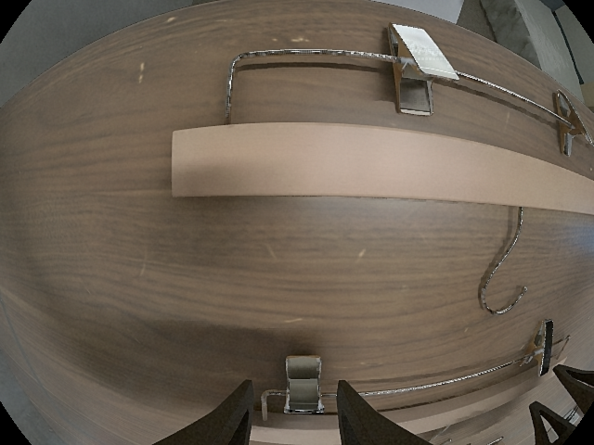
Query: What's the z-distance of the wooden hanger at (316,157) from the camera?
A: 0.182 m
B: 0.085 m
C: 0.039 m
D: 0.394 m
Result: B
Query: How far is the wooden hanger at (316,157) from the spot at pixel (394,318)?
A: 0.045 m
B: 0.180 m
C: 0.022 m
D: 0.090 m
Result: D
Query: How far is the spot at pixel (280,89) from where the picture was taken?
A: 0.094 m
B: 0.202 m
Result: A
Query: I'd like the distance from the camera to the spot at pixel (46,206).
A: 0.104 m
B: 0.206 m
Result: A
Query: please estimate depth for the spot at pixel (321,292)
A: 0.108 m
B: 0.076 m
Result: A
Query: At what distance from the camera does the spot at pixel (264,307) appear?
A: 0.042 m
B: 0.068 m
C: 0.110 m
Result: C
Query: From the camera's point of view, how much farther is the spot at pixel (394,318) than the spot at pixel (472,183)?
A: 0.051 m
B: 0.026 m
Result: B
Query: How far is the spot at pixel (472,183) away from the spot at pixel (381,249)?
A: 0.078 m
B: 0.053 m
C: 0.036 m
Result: B
